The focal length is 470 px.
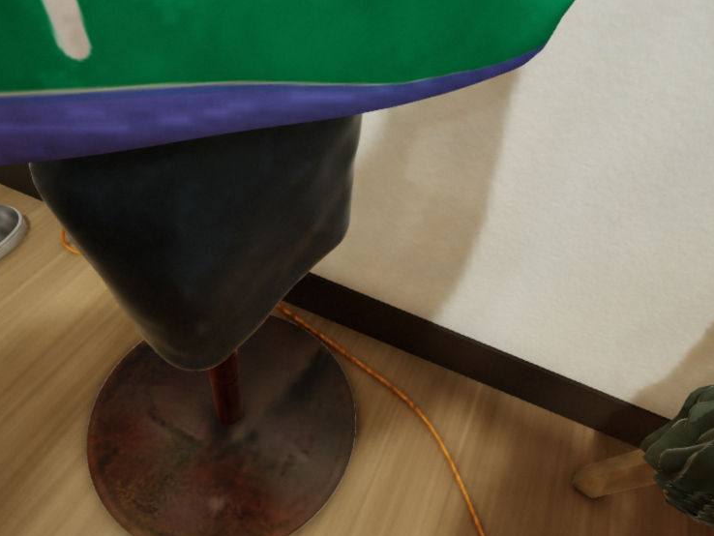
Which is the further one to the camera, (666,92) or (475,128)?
(475,128)

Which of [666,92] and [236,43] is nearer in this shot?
[236,43]

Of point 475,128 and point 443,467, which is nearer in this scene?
point 475,128

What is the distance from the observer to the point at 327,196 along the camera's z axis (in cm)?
31.1

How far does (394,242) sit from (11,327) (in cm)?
61.8

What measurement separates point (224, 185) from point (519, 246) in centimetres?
45.9

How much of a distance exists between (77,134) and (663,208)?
1.785 ft

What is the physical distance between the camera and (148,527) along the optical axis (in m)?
0.578

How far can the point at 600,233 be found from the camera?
54.2cm

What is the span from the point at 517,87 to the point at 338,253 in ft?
1.160

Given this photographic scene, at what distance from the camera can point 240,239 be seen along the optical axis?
9.96 inches

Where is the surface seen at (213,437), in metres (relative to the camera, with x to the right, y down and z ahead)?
(-0.208, 0.248, 0.663)

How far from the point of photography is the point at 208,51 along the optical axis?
128 millimetres

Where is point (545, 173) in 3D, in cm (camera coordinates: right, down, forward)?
(20.7, -10.2, 51.8)

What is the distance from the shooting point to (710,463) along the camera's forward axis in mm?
383

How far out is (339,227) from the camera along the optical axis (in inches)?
14.14

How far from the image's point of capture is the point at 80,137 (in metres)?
0.125
